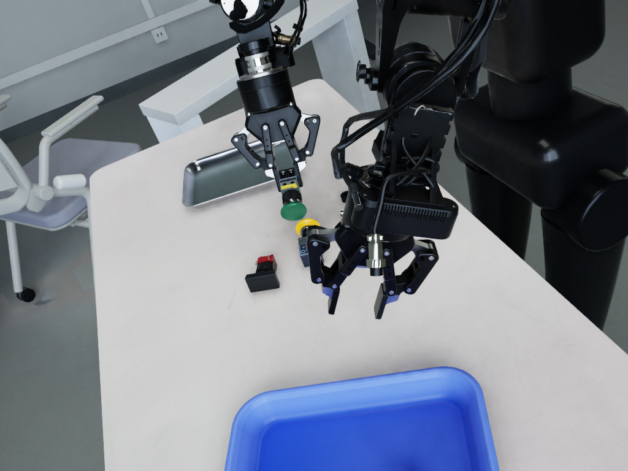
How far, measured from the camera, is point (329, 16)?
6.386ft

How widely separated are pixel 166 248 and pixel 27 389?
1.271m

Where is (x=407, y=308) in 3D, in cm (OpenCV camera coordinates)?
(12.4, 9.7, 80.1)

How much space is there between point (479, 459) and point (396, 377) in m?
0.125

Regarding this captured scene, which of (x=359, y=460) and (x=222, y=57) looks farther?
(x=222, y=57)

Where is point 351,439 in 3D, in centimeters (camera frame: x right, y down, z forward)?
(4.2, 22.6, 66.8)

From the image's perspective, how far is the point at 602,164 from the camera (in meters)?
0.907

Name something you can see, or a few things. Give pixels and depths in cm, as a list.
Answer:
- black switch (269, 276): 88.9 cm
- push button switch (288, 182): 89.9 cm

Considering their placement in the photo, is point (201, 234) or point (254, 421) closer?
point (254, 421)

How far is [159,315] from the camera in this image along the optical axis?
0.934m

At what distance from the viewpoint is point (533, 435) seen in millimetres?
617

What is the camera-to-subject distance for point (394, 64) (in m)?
0.515

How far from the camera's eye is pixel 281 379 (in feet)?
2.519

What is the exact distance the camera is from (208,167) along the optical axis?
1.265 m

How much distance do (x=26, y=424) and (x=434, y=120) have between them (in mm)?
1844

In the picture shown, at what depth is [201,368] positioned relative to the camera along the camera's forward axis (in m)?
0.821

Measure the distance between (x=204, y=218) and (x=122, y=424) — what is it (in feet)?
1.425
